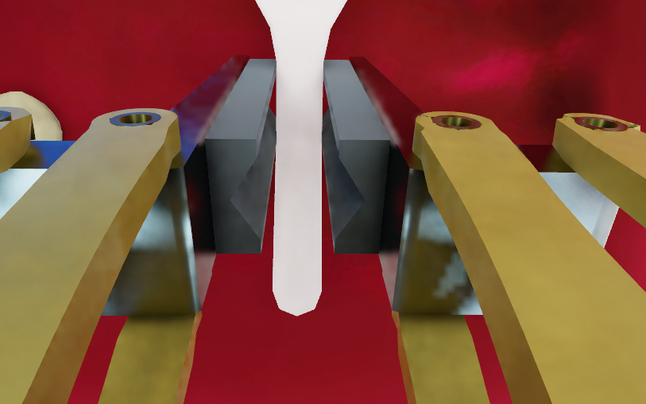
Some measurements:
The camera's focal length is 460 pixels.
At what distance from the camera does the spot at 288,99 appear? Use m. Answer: approximately 0.121 m
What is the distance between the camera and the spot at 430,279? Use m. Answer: approximately 0.063 m
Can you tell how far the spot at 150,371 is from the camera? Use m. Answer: approximately 0.055 m
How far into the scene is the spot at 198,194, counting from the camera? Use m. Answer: approximately 0.063 m
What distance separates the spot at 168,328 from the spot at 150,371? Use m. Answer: approximately 0.008 m
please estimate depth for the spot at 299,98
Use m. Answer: approximately 0.121 m
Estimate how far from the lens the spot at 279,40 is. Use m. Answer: approximately 0.115 m
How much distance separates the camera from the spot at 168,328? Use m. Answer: approximately 0.062 m
